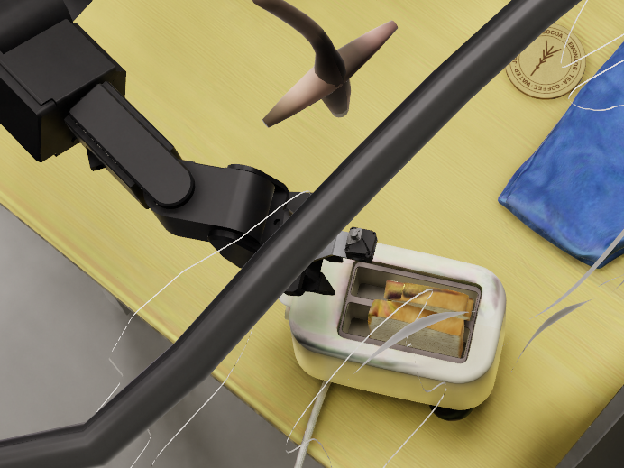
Determine whether the spot at pixel x=63, y=24 is located at a distance greater than 4 metres from the camera. Return a boolean. Answer: False
What distance is the spot at pixel x=556, y=184 from the camera at, in meters? Answer: 2.09 metres
What's the distance to the spot at pixel x=279, y=211 from the camera position, in meters? Answer: 1.72 metres
